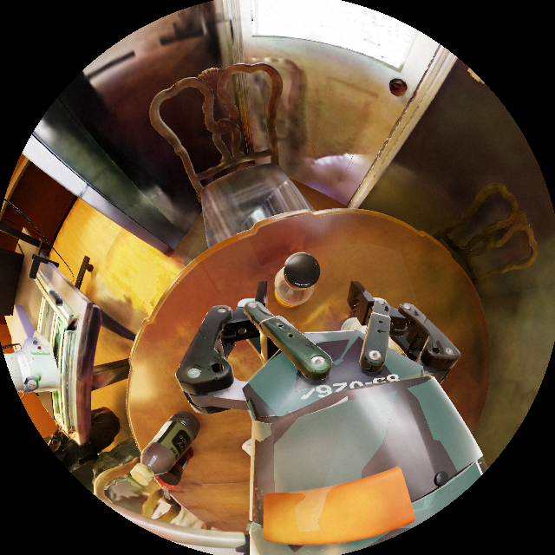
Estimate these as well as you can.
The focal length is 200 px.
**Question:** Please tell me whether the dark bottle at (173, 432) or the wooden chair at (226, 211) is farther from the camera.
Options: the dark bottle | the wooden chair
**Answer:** the wooden chair

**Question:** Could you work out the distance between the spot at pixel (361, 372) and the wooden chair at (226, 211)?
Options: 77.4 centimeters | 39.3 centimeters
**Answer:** 77.4 centimeters

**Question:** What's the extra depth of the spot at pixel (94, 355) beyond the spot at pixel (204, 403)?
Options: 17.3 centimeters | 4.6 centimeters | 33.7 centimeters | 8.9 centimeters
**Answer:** 33.7 centimeters

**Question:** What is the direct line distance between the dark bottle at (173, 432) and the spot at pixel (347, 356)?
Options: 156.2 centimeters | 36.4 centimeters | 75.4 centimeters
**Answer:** 36.4 centimeters

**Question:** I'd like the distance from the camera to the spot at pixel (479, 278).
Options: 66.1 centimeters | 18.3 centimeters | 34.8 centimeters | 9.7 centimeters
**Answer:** 66.1 centimeters

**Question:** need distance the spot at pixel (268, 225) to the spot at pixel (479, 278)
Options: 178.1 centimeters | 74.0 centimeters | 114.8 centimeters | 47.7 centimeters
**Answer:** 114.8 centimeters

